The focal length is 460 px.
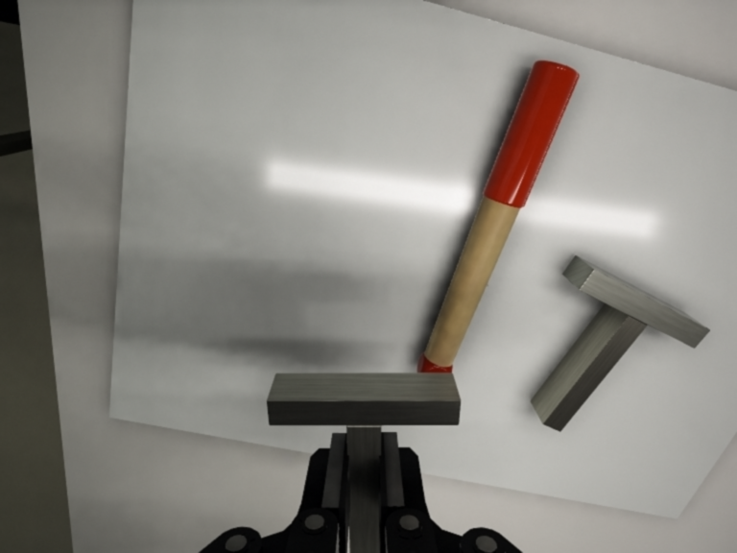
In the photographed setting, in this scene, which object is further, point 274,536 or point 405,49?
point 405,49

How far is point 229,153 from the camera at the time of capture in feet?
0.578

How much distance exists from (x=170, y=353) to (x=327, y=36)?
0.482ft

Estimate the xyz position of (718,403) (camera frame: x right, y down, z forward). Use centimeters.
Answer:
(16.9, 6.1, 22.4)

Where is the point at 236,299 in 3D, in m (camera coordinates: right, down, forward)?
(-0.056, 0.010, 0.199)

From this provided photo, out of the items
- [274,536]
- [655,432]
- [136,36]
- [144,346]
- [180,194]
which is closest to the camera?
[274,536]

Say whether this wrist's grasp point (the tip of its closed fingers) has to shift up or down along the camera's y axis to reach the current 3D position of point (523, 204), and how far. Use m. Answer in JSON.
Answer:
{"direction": "up", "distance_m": 0.091}

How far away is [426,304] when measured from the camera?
202mm

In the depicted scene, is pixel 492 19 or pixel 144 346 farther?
pixel 144 346

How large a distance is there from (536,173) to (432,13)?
6.7 centimetres

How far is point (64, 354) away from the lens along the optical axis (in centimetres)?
21.4

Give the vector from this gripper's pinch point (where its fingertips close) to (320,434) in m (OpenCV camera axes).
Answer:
(-0.022, 0.013, 0.063)

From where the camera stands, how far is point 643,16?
167mm

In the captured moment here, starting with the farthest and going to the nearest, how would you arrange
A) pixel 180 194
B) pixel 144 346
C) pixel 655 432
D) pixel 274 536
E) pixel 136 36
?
pixel 655 432 → pixel 144 346 → pixel 180 194 → pixel 136 36 → pixel 274 536

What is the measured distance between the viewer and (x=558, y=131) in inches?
6.91

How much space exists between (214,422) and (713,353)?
0.235 m

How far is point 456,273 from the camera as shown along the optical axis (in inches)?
7.31

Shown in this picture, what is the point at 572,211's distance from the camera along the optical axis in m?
0.187

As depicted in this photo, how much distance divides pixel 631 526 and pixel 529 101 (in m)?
0.245

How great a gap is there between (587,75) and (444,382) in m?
0.122

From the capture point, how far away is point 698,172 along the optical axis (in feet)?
0.598

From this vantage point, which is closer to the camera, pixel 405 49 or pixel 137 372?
pixel 405 49

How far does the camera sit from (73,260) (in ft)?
0.646

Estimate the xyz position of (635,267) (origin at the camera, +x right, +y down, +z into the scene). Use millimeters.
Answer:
(113, -4, 197)

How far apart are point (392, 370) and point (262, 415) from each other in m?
0.066

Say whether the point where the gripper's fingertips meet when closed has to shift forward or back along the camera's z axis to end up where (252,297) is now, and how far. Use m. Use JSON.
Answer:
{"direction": "forward", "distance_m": 0.035}

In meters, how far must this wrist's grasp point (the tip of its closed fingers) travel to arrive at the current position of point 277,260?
0.085
